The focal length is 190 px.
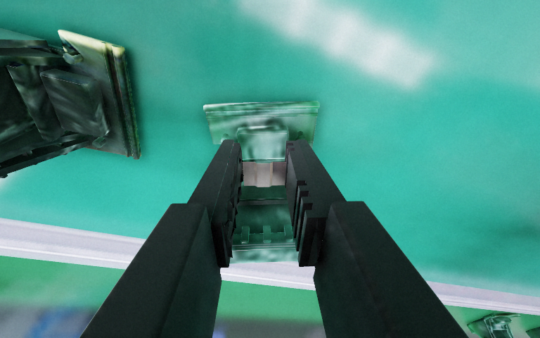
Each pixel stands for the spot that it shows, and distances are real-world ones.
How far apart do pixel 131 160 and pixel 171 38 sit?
74 millimetres

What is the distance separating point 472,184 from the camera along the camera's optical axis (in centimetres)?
13.7

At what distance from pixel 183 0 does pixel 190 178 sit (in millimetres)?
90

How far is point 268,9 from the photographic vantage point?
0.242 ft

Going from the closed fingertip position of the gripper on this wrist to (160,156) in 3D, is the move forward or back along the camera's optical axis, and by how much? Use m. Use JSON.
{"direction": "forward", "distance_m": 0.043}

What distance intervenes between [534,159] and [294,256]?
173 mm

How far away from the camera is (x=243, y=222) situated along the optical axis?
0.09 metres

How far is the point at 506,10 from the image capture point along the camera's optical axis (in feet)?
0.25

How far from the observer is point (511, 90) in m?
0.10

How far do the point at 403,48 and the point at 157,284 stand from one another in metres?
0.12

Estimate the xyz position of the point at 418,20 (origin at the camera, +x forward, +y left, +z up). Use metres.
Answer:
(0.077, -0.060, 0.060)

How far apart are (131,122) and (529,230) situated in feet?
1.08

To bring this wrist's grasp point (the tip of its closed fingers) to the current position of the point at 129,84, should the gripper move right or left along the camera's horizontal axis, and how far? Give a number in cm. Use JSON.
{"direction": "left", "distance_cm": 6.2}

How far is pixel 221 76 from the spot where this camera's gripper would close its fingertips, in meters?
0.05

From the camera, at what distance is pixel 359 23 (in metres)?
0.08

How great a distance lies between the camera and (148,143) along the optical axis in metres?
0.11

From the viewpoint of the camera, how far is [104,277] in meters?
0.21

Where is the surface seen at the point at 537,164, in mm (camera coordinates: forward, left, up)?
(127, -178, 3)

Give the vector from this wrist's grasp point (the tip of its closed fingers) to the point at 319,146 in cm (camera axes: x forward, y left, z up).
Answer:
(4.2, -3.1, 1.0)

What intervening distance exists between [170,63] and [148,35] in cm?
1.2

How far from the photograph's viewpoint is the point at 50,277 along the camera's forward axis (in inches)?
8.00

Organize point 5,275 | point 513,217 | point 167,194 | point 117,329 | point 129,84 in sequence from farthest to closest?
point 5,275, point 513,217, point 167,194, point 129,84, point 117,329

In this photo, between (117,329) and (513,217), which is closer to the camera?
(117,329)

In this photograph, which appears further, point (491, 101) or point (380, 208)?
point (380, 208)

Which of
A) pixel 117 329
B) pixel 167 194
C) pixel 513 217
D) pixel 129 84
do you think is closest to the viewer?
pixel 117 329

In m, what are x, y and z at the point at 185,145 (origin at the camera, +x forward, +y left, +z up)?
(0.110, 0.049, 0.014)

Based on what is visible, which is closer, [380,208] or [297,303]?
[380,208]
